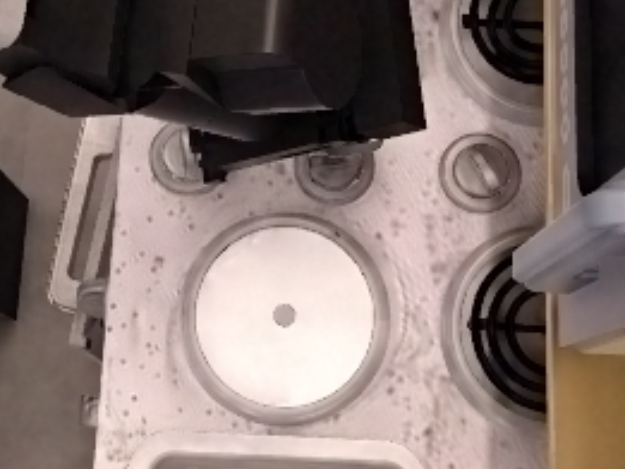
Q: How far is pixel [235, 321] from me, looking through this camera? Answer in a sentence.
A: Pixel [235, 321] sits about 777 millimeters away.
Q: How far is pixel [176, 10] from me, looking through this camera? Answer in a sentence.
A: Pixel [176, 10] sits about 519 millimeters away.
Q: How far is the stove knob @ [480, 180] from me, looking through this camera? Answer in a sentence.
A: The stove knob @ [480, 180] sits about 792 millimeters away.
Q: How far is pixel [264, 101] from me, looking through this camera? Answer in a sentence.
A: Pixel [264, 101] sits about 529 millimeters away.
